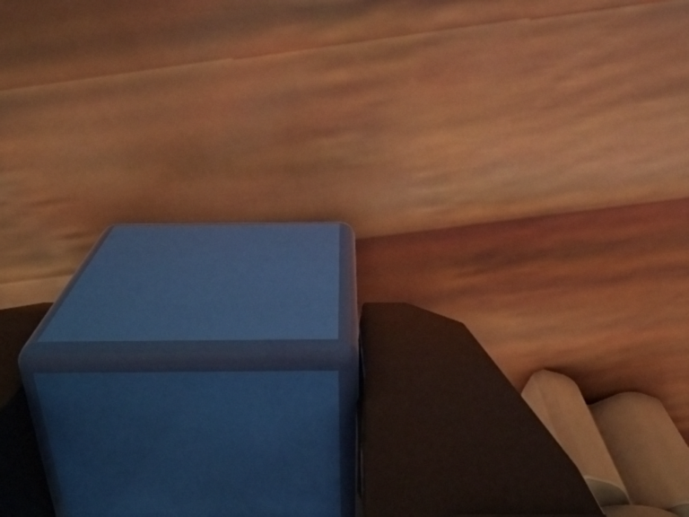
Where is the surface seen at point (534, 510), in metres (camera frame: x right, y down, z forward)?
(0.013, 0.018, 0.053)

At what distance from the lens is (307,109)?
0.346 feet

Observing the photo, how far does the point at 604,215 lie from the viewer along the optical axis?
113mm

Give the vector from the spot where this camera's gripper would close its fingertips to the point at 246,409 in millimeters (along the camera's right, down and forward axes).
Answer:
(5, -1, -23)

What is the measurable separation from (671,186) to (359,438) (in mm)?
73

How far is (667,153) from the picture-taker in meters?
0.108

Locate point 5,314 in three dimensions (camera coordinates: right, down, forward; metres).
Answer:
(-0.037, 0.006, 0.081)

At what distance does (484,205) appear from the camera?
0.368ft

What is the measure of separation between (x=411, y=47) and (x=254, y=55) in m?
0.021

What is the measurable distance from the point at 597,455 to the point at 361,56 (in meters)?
0.066

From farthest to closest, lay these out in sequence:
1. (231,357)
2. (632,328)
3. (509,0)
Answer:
(632,328) → (509,0) → (231,357)

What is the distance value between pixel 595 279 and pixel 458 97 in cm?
3.7

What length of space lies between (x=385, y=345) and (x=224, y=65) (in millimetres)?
49

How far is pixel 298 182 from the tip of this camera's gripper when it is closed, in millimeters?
33

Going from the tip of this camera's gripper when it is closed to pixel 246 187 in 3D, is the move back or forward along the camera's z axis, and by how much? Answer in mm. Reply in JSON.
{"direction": "forward", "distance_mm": 20}

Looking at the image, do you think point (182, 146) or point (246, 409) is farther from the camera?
point (182, 146)

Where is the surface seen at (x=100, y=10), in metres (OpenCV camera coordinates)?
(-0.032, -0.033, 0.099)

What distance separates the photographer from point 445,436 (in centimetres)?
6.0

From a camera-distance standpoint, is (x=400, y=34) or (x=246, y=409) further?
(x=400, y=34)

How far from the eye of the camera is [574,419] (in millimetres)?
114

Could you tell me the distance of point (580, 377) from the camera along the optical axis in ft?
0.415

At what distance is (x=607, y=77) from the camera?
103mm

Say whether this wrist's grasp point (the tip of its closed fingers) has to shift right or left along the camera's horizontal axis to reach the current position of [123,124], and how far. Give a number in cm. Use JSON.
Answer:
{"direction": "left", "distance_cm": 1.8}

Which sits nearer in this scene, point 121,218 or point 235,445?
point 235,445

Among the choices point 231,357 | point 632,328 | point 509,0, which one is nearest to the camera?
point 231,357

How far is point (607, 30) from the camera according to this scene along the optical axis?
0.330ft

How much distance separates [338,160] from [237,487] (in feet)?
0.174
